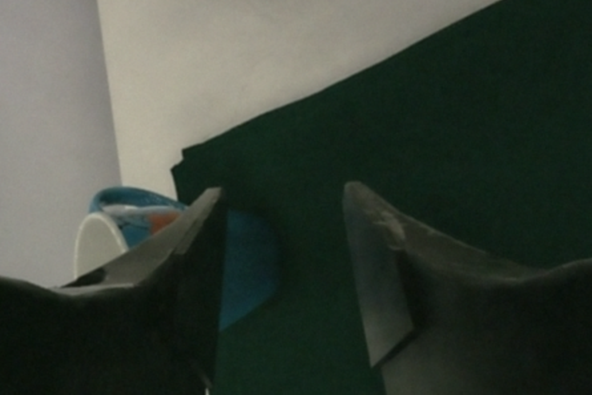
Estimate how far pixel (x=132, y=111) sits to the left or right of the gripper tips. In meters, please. Left by 0.137 m
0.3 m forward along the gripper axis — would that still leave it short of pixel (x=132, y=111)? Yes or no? No
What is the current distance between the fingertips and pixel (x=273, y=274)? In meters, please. 0.124 m
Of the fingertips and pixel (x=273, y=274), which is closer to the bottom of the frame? Pixel (x=273, y=274)
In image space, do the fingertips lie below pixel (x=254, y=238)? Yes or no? No
